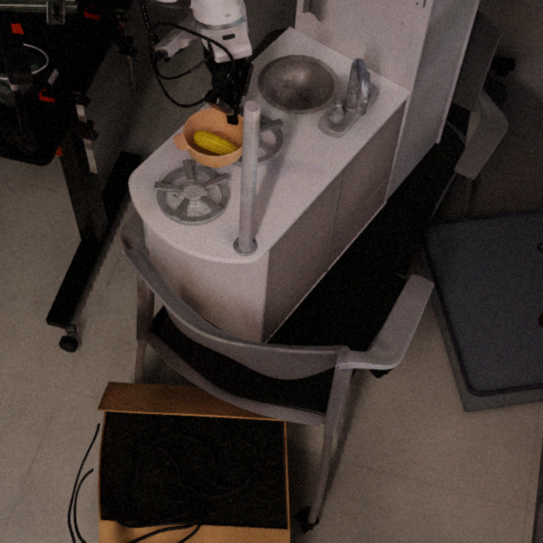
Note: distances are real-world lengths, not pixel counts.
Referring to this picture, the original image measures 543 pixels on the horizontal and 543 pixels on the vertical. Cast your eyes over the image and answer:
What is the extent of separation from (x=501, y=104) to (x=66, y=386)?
4.647 ft

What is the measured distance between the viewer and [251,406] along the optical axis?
2.074 m

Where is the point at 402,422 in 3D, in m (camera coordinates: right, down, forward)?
(0.338, 0.388, 2.563)

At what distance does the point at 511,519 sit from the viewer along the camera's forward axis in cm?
242.9

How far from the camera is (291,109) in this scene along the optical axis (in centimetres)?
195.7

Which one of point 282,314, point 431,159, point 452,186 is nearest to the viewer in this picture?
point 282,314

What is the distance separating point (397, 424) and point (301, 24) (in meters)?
1.065

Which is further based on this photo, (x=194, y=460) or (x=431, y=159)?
(x=431, y=159)

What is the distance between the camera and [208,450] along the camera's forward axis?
215.7 cm

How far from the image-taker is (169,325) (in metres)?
2.183

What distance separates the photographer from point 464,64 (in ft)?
7.571

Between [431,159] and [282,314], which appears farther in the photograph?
[431,159]

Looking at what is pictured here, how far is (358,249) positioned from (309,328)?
261 millimetres

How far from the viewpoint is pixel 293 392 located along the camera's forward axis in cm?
208.5

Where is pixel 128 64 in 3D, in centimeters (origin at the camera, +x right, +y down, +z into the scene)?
(-33.6, -48.7, 233.5)

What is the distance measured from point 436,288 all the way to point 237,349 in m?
0.849

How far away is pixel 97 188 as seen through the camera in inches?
102.69

